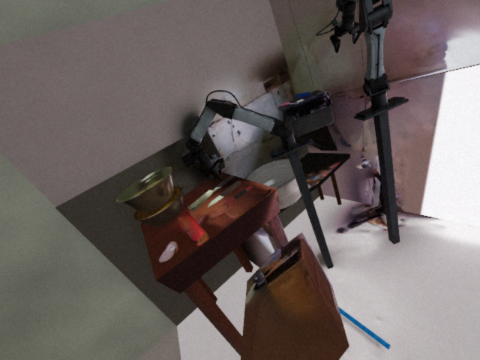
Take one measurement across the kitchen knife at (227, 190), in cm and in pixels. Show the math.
Real size ≈ 21.2 cm
Endpoints: (208, 205), (240, 181)
Apparent size = √((240 − 208)² + (205 − 181)²) = 40 px
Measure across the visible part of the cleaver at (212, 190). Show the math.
Real size ≈ 31.1 cm
Endpoints: (190, 209), (231, 175)
Apparent size = √((231 − 190)² + (209 − 175)²) = 53 px
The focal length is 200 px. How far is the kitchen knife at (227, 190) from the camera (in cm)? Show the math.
Depth = focal length × real size ÷ apparent size = 200 × 21.2 ÷ 40 = 106.0 cm
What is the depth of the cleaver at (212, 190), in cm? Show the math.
Depth = focal length × real size ÷ apparent size = 200 × 31.1 ÷ 53 = 117.4 cm
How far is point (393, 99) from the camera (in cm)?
94.9
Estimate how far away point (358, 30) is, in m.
1.00
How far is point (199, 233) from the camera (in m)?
0.80
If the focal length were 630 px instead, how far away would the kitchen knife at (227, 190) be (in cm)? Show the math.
Depth = focal length × real size ÷ apparent size = 630 × 21.2 ÷ 40 = 333.9 cm
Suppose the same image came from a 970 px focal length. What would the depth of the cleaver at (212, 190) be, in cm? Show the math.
Depth = focal length × real size ÷ apparent size = 970 × 31.1 ÷ 53 = 569.2 cm
